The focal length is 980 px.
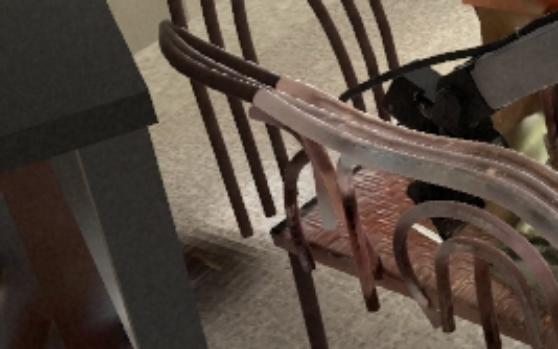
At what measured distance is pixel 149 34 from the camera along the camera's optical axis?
2869 millimetres

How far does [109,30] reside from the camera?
60.5 cm

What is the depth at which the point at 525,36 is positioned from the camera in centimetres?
91.7

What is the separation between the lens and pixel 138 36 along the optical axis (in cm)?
284.1

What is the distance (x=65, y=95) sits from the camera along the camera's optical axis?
0.538m

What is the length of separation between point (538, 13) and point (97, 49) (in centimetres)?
60.9

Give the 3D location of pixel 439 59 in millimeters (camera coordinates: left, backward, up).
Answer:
(-162, -976, 116)

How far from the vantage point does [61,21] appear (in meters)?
0.631

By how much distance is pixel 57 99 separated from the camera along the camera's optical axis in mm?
536

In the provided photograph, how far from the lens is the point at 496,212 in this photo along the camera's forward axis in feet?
3.973

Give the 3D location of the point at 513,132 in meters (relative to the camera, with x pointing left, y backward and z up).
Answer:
(-0.281, -1.159, 0.050)

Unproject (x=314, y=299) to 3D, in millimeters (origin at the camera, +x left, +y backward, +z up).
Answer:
(-50, -1358, -171)

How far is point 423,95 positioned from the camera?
1048 millimetres
